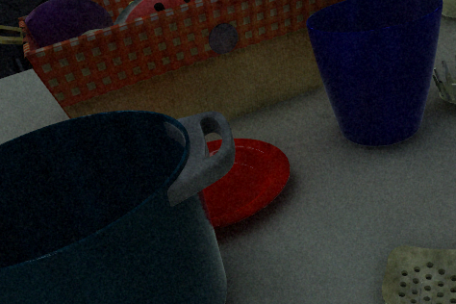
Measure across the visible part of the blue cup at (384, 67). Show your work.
Actual size: about 6.5 cm
Edges: (323, 83), (435, 55)
Size in pixels = sqrt((435 - 323)^2 + (83 - 55)^2) = 115 px
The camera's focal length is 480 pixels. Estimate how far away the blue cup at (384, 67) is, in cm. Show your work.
Distance = focal length * actual size / size in pixels = 480 * 6.5 / 115 = 27.1 cm
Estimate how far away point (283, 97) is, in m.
0.40
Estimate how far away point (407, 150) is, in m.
0.30
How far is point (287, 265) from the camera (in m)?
0.23
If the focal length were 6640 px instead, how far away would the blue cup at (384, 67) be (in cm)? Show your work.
Distance = focal length * actual size / size in pixels = 6640 * 6.5 / 115 = 375.3 cm
